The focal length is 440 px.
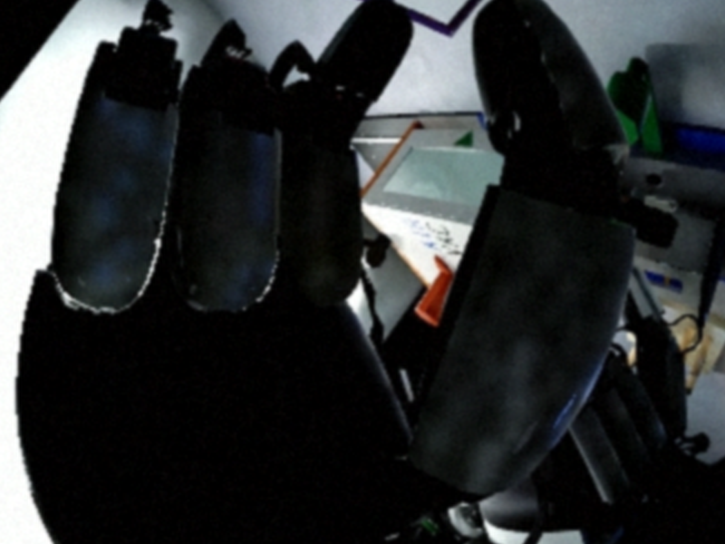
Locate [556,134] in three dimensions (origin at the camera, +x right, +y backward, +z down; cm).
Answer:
(3.3, -6.6, -2.3)

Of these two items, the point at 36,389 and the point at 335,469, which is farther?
the point at 335,469

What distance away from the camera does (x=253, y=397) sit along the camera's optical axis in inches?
3.25

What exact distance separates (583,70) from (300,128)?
0.182 ft

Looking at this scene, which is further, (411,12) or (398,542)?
(411,12)

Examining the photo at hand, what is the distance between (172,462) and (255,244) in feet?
0.126

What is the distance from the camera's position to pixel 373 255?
1.195 feet

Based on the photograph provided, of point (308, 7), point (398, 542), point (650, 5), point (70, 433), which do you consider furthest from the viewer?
point (308, 7)

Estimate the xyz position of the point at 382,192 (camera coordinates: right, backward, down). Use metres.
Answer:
(0.016, -0.330, -0.060)

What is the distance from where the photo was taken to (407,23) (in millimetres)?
107

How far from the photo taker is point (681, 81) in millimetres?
174

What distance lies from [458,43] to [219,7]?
0.847 ft

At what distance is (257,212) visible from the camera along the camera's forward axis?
0.216 feet

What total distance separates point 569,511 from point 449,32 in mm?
217

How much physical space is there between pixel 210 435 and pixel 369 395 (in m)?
0.042

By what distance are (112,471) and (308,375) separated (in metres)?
0.048

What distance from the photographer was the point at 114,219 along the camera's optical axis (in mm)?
49

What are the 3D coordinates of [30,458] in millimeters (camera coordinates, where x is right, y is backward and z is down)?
(-55, -53, 31)

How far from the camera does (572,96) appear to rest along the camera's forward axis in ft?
0.212

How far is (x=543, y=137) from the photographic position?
2.64 inches

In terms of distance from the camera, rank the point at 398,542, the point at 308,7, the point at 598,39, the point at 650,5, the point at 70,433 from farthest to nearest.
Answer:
the point at 308,7 > the point at 598,39 > the point at 650,5 > the point at 398,542 > the point at 70,433

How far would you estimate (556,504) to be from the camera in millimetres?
159

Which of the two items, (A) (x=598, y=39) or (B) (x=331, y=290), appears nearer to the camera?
(B) (x=331, y=290)
